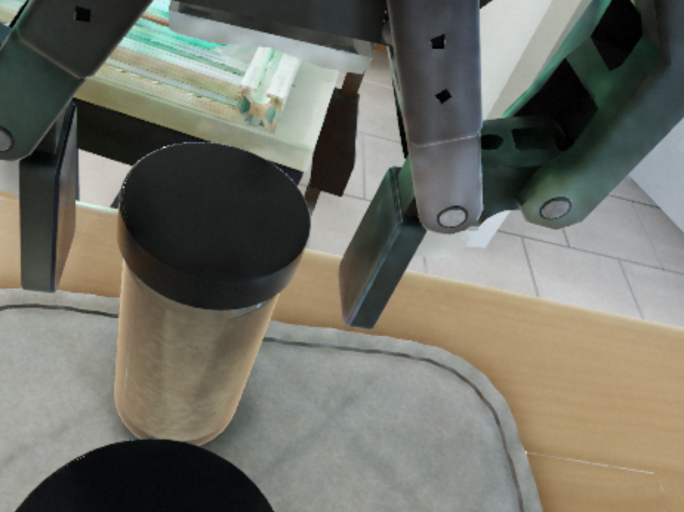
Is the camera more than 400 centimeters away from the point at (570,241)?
No.
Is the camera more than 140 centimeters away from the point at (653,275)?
Yes.
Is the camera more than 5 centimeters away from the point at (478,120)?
Yes.
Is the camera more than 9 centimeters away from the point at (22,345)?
Yes.
